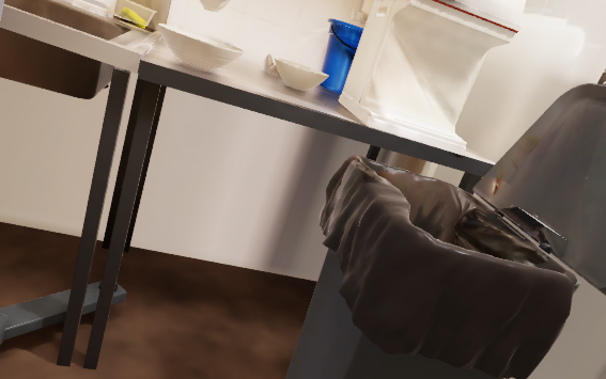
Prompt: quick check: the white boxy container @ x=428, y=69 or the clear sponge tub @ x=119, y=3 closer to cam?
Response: the white boxy container

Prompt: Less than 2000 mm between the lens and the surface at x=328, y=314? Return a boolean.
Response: true

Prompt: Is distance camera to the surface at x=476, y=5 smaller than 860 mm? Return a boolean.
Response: false

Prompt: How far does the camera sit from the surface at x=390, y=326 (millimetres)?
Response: 746 mm

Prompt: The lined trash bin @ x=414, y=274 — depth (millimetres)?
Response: 740 mm

